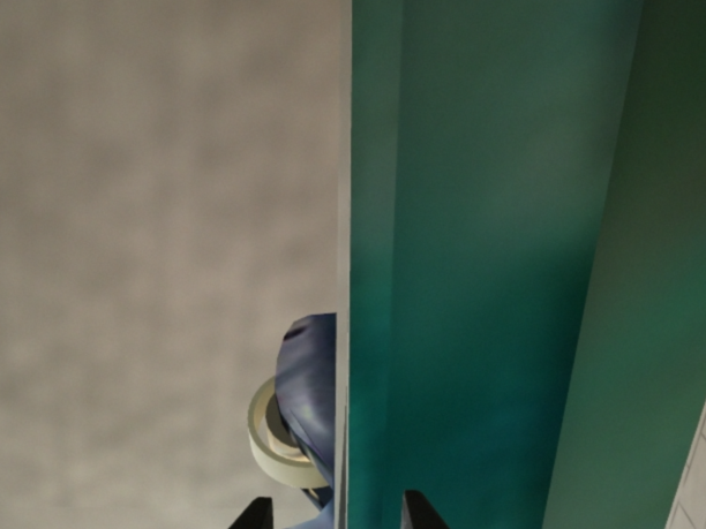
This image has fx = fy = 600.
[INFO] lens-to-point at <396, 519> distance: 17.3 cm
[INFO] range to the point at <442, 53>: 12.0 cm
[INFO] nearest to cam (the point at <312, 424>|the point at <517, 148>): the point at <517, 148>
